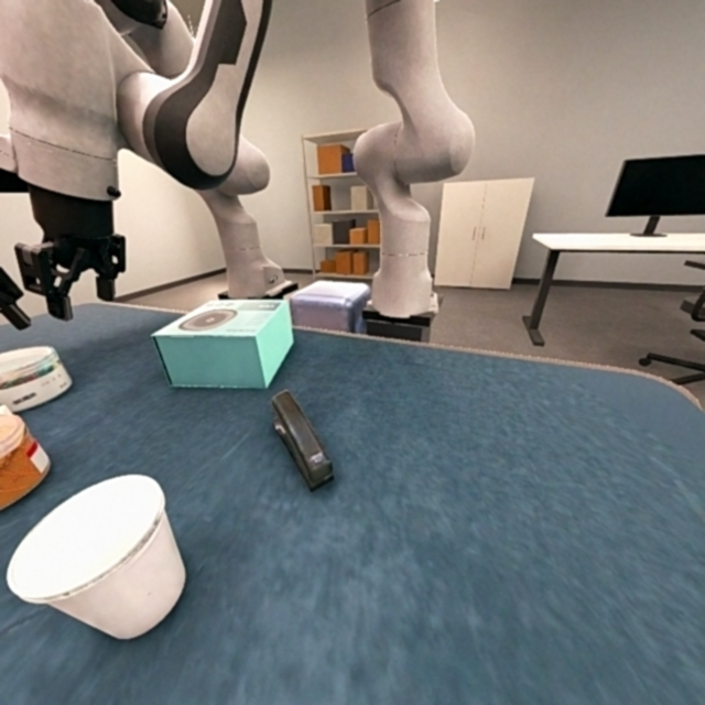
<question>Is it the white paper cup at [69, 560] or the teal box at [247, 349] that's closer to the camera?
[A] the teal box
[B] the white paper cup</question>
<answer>B</answer>
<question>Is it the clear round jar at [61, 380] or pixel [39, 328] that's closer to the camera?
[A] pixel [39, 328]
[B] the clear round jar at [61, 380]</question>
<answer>B</answer>
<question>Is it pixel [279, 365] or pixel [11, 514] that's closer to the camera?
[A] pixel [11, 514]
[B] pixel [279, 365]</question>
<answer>A</answer>
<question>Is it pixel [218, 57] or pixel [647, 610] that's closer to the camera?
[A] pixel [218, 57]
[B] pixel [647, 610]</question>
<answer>B</answer>
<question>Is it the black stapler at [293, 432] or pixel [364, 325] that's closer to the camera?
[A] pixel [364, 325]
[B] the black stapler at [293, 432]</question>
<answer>B</answer>
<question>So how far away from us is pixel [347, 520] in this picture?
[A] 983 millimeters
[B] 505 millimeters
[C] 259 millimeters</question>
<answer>C</answer>
